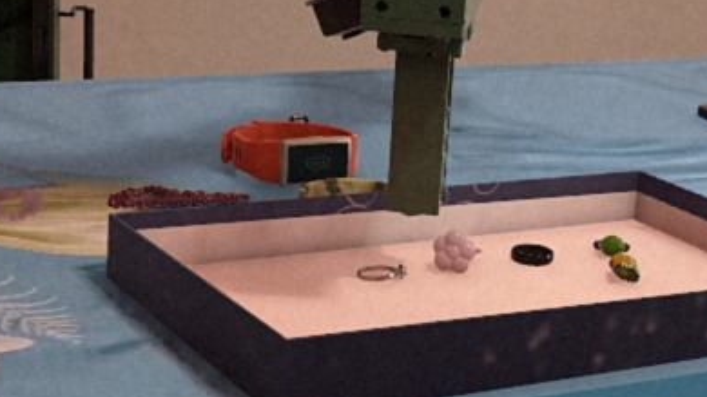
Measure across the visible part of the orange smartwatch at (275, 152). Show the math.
Actual size ≈ 7.9 cm
Endpoints: (221, 159), (357, 144)
Size in pixels = sqrt((357 - 221)^2 + (159 - 144)^2) = 137 px
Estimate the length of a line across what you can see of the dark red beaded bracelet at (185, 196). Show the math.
Actual size ≈ 7.5 cm
Endpoints: (108, 196), (249, 196)
Size in pixels = 249 - 108 = 141 px
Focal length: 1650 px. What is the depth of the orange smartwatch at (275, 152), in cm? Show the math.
Depth = focal length * actual size / size in pixels = 1650 * 7.9 / 137 = 95.1 cm
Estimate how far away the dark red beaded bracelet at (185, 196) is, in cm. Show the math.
Depth = focal length * actual size / size in pixels = 1650 * 7.5 / 141 = 87.8 cm
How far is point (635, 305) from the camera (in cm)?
68.4
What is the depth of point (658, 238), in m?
0.882
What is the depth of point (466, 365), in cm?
64.9
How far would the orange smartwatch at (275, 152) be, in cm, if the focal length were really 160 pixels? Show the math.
Depth = focal length * actual size / size in pixels = 160 * 7.9 / 137 = 9.2 cm
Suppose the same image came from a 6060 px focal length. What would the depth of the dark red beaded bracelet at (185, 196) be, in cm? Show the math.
Depth = focal length * actual size / size in pixels = 6060 * 7.5 / 141 = 322.3 cm
